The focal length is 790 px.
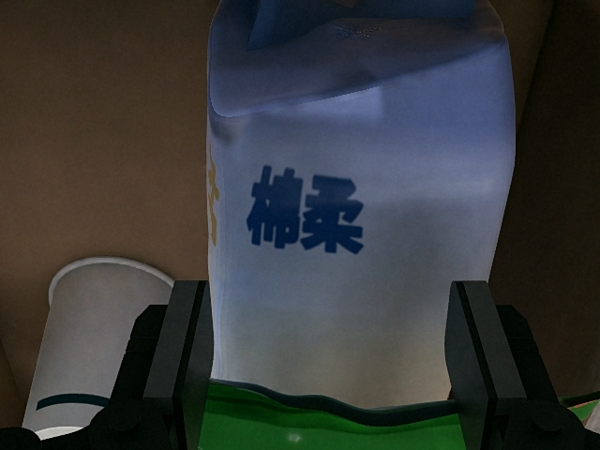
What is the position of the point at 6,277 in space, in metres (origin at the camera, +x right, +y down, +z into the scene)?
(-0.140, 0.025, 0.376)

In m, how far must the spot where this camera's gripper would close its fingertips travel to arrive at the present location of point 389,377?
0.091

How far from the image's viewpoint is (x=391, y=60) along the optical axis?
0.707 feet

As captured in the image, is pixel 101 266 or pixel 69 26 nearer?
pixel 69 26

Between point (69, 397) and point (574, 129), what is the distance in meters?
0.215

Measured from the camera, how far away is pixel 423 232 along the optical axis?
0.712 feet

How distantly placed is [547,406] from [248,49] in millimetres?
146

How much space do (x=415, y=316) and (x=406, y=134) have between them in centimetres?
5.8

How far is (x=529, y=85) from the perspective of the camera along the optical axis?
0.299 m

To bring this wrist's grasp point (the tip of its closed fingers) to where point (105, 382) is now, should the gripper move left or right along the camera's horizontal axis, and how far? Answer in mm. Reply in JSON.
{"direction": "left", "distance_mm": 86}

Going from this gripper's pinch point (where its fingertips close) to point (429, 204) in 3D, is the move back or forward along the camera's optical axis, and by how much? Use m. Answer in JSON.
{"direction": "forward", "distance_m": 0.044}

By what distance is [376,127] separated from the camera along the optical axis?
21.0 cm

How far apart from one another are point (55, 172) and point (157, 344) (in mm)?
207

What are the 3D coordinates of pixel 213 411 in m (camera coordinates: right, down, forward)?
(-0.019, 0.042, 0.176)

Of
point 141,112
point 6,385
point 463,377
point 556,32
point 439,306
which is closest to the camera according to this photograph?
point 463,377

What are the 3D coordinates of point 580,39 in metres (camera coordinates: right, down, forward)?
(0.091, -0.060, 0.254)

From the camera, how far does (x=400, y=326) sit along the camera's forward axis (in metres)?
0.238

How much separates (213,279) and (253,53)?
0.071 m

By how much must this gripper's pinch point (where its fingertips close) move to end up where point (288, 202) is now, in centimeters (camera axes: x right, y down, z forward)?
(-1.0, -2.8, 4.8)

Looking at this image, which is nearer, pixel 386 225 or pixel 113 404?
pixel 113 404

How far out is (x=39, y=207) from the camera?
347 millimetres

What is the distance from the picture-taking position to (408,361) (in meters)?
0.248

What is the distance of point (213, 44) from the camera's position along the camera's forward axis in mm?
241

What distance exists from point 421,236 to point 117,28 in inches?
5.64

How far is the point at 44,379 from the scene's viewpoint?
0.327 meters

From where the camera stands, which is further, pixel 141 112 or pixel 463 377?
pixel 141 112

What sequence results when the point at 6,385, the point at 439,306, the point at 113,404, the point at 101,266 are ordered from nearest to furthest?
the point at 113,404
the point at 439,306
the point at 101,266
the point at 6,385
